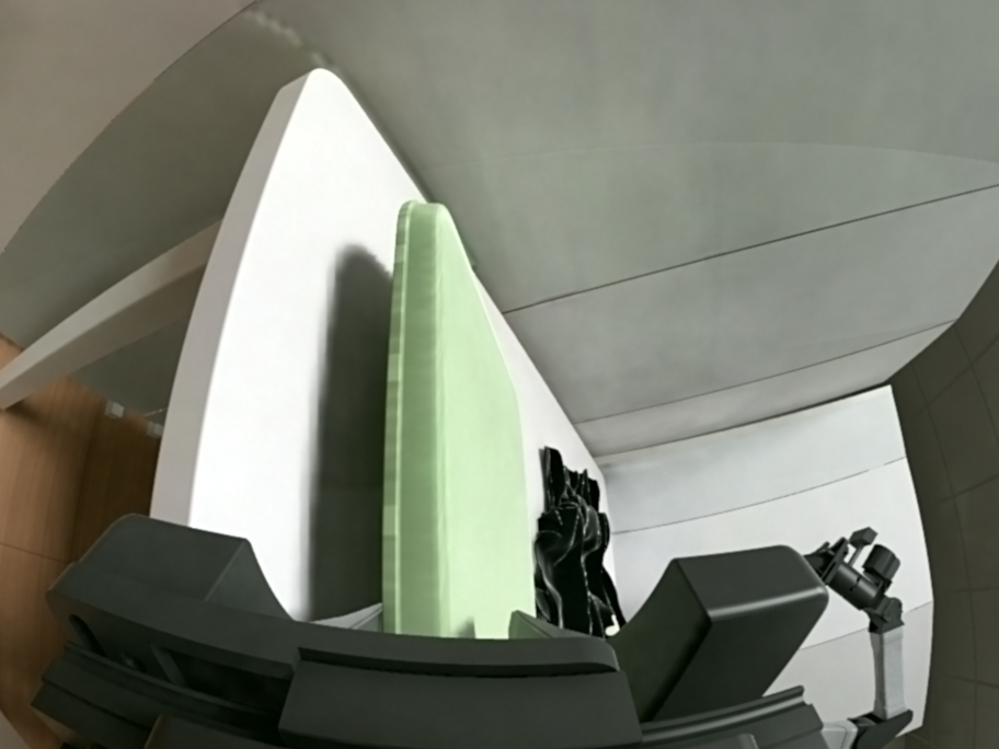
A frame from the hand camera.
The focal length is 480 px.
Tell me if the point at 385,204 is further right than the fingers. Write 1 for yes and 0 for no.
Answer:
0
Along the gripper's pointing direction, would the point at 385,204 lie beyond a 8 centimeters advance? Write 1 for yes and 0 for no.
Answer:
1
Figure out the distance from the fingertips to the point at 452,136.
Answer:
31.7 centimeters
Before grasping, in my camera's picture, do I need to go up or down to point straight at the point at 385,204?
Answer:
Up
